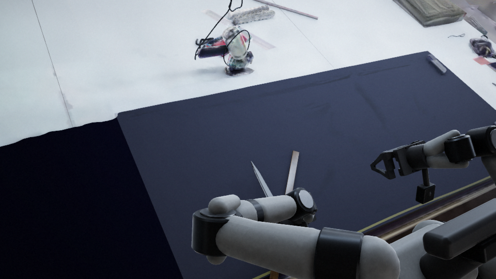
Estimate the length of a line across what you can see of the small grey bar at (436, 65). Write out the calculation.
Real span ≈ 12.6 cm
Endpoints: (427, 55), (444, 73)
Span in pixels = sqrt((444 - 427)^2 + (73 - 55)^2) = 25 px
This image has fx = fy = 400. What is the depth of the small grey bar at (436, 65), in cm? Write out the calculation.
Distance = focal length * real span / span in pixels = 400 * 12.6 / 25 = 201.6 cm
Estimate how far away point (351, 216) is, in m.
1.298
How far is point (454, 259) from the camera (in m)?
0.592
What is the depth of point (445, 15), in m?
2.348
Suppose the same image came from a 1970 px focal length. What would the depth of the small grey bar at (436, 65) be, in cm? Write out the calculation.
Distance = focal length * real span / span in pixels = 1970 * 12.6 / 25 = 992.9 cm
